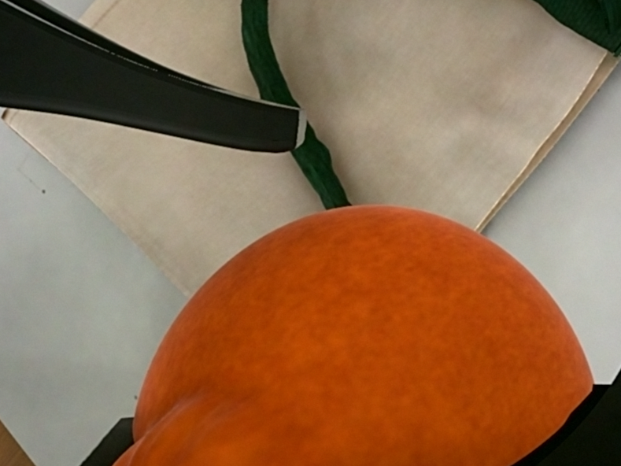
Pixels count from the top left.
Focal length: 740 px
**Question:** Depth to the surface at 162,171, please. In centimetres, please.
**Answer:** 36.9 cm

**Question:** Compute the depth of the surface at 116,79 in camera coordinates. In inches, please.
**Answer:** 4.3 in

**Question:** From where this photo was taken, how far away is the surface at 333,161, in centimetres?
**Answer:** 35.9 cm

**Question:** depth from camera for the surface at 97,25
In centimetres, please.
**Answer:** 40.3 cm

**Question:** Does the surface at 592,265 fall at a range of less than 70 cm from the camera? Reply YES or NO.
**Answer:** YES

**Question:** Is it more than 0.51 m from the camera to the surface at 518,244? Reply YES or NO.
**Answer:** NO

